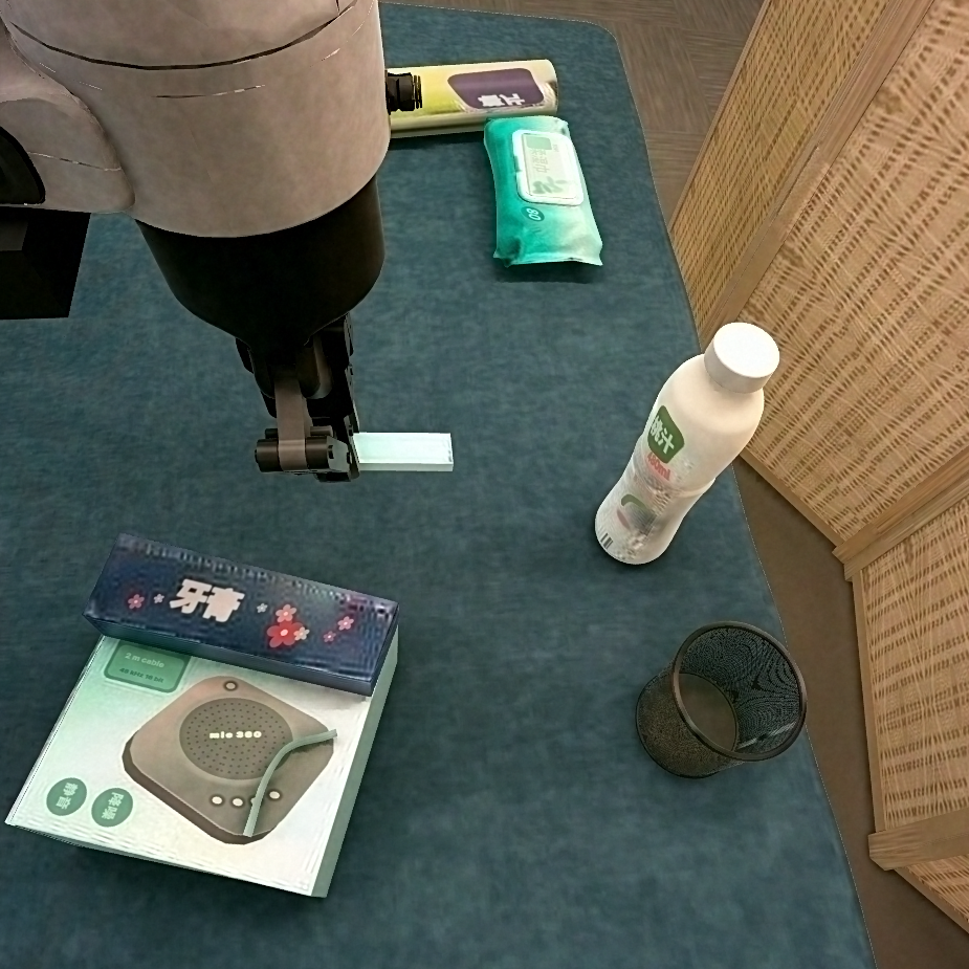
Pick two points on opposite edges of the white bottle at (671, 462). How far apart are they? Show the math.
Actual size ≈ 6.0 cm
Edge pixels: (636, 443), (711, 485)
Size in pixels = sqrt((711 - 636)^2 + (485 - 443)^2) = 86 px
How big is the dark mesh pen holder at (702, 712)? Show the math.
Actual size ≈ 12.6 cm
Edge pixels: (635, 722), (800, 673)
Size in pixels = sqrt((800 - 635)^2 + (722 - 673)^2) = 172 px
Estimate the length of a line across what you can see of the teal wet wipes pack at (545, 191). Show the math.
Actual size ≈ 9.3 cm
Edge pixels: (495, 195), (586, 188)
Size in pixels = sqrt((586 - 495)^2 + (195 - 188)^2) = 91 px
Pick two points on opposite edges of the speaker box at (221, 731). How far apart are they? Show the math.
Actual size ≈ 16.8 cm
Edge pixels: (68, 699), (366, 763)
Size in pixels = sqrt((366 - 68)^2 + (763 - 699)^2) = 305 px
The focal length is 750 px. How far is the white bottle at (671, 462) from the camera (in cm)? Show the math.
Distance from the camera = focal length * actual size / size in pixels = 750 * 6.0 / 86 = 52.3 cm
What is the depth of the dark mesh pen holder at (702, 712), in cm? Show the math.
Distance from the camera = focal length * actual size / size in pixels = 750 * 12.6 / 172 = 54.9 cm
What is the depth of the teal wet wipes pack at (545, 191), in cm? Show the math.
Distance from the camera = focal length * actual size / size in pixels = 750 * 9.3 / 91 = 76.6 cm
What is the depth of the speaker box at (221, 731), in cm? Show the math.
Distance from the camera = focal length * actual size / size in pixels = 750 * 16.8 / 305 = 41.3 cm
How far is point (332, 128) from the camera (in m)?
0.188
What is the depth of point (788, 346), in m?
1.341
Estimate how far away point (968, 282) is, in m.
1.046
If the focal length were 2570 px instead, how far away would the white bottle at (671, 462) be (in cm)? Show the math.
Distance from the camera = focal length * actual size / size in pixels = 2570 * 6.0 / 86 = 179.3 cm
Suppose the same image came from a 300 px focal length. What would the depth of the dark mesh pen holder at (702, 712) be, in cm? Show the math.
Distance from the camera = focal length * actual size / size in pixels = 300 * 12.6 / 172 = 22.0 cm
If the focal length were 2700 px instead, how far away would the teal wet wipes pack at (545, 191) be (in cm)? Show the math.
Distance from the camera = focal length * actual size / size in pixels = 2700 * 9.3 / 91 = 275.9 cm
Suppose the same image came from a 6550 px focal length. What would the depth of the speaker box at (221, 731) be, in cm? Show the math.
Distance from the camera = focal length * actual size / size in pixels = 6550 * 16.8 / 305 = 360.8 cm
